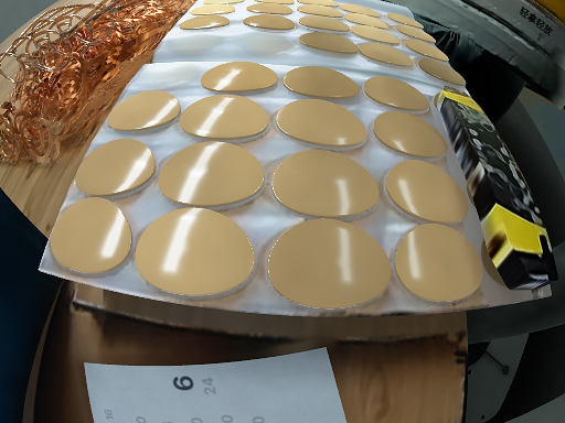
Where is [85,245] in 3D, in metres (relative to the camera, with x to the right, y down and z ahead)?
(-0.086, 0.015, 0.095)

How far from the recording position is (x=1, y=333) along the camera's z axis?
73 millimetres

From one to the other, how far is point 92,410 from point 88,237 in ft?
0.350

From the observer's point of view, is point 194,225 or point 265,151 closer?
point 194,225

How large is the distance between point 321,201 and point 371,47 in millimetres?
166

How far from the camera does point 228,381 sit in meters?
0.118

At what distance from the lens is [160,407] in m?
0.107

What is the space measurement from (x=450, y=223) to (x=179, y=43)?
23.9 centimetres

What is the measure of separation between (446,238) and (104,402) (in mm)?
201

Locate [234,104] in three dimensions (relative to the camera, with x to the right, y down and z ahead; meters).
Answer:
(-0.027, -0.060, 0.141)

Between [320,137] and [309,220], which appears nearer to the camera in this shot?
[309,220]

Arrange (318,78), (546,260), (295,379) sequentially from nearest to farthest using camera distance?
(546,260), (295,379), (318,78)

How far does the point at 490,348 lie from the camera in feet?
1.631

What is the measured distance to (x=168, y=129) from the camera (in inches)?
5.31

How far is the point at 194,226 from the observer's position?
10.4 centimetres

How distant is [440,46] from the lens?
0.404 metres

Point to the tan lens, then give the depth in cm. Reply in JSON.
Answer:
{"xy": [242, 83], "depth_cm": 15.1}

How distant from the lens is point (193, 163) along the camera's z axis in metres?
0.119
